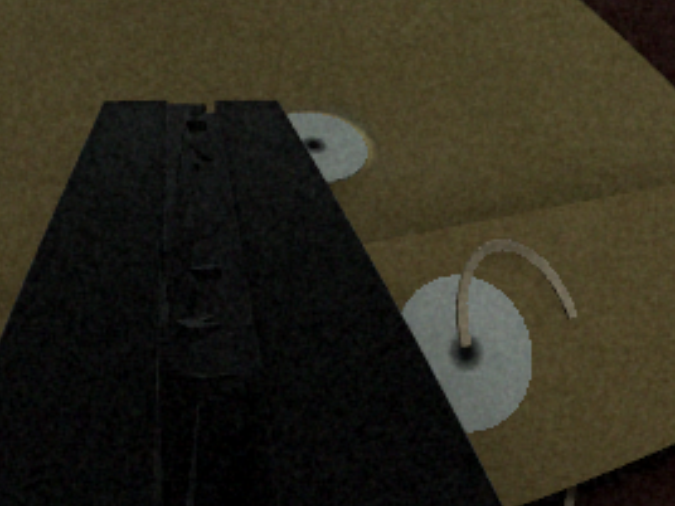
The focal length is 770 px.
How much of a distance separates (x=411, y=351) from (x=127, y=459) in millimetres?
15

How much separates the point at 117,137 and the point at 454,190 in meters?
0.11

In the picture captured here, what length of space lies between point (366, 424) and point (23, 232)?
0.414 feet

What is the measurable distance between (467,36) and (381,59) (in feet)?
0.10

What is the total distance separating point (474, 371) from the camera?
0.12 meters

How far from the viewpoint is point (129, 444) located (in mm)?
29

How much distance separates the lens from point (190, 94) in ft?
0.58

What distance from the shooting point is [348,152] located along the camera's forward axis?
0.17 m

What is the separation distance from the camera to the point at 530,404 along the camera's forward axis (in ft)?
0.40

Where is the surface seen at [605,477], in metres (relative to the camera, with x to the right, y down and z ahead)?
(0.052, 0.042, 0.137)

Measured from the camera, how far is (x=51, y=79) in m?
0.17

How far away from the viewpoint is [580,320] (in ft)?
0.43

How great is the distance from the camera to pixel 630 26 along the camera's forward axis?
0.26 metres

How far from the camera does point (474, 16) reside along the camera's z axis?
0.22m

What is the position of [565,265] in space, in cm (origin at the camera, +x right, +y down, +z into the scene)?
(4.0, 0.2, 13.2)

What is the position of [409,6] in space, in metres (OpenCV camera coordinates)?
(0.023, -0.072, 0.220)
